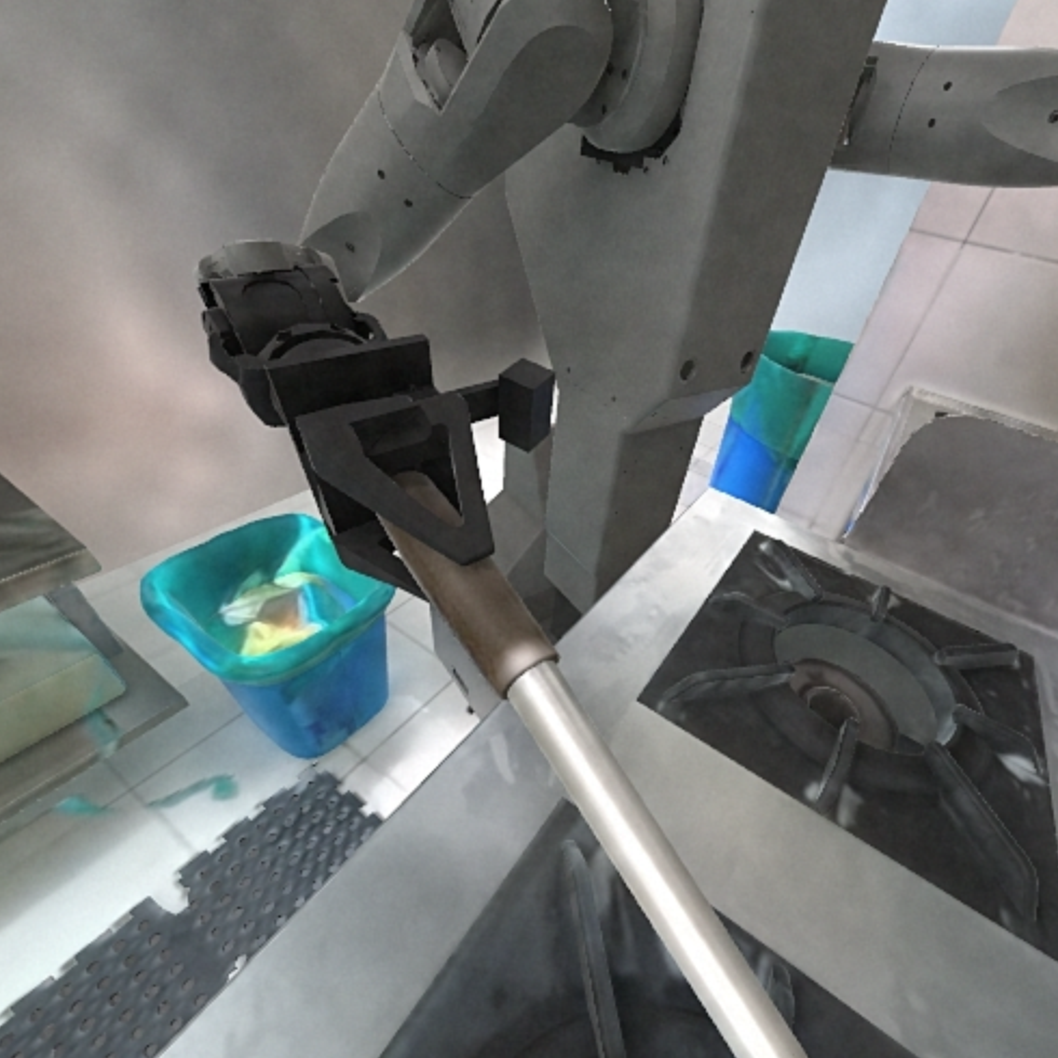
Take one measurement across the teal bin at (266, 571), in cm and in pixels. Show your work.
Actual size ≈ 49.5 cm
Edge pixels: (209, 539), (379, 710)
Size in the image = √((379 - 209)² + (710 - 539)²) = 241 px
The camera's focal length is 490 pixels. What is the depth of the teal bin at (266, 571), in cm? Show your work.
Distance from the camera = focal length · actual size / size in the image = 490 · 49.5 / 241 = 100.6 cm
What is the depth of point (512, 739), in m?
0.348
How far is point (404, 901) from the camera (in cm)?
26.9
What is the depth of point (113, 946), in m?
0.800
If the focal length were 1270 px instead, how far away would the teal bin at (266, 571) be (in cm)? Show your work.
Distance from the camera = focal length · actual size / size in the image = 1270 · 49.5 / 241 = 260.9 cm
